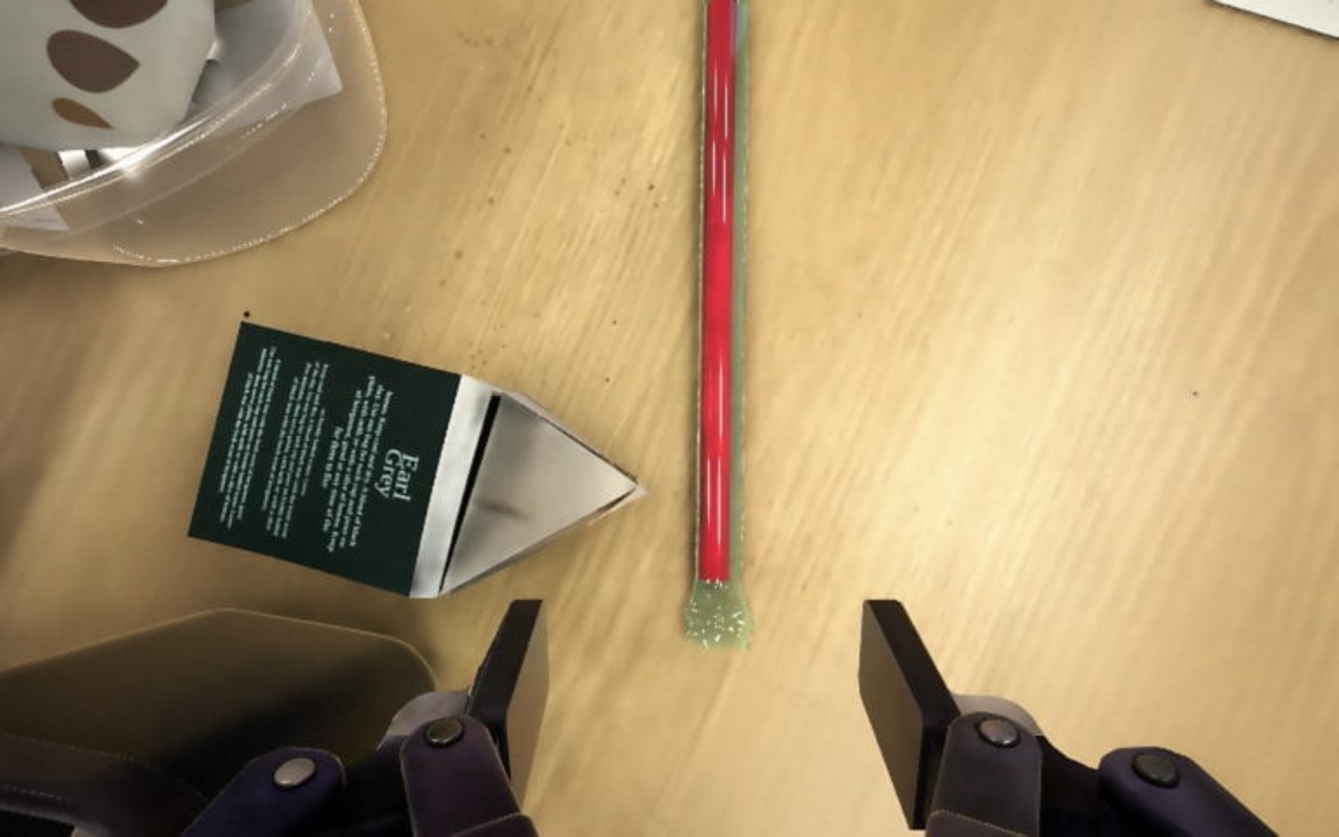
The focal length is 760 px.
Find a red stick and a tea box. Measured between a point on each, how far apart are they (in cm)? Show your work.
Red stick: pixel (719, 370), depth ≈ 28.3 cm
Tea box: pixel (387, 497), depth ≈ 23.3 cm
Gap across the image ≈ 11.3 cm
Depth gap = 28.3 − 23.3 = 5.0 cm
Total distance = √(gap across the image² + depth gap²) = √(11.3² + 5.0²) = 12.4 cm
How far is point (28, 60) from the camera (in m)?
0.242
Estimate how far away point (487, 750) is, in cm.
10.2
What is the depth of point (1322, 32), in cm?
29.2
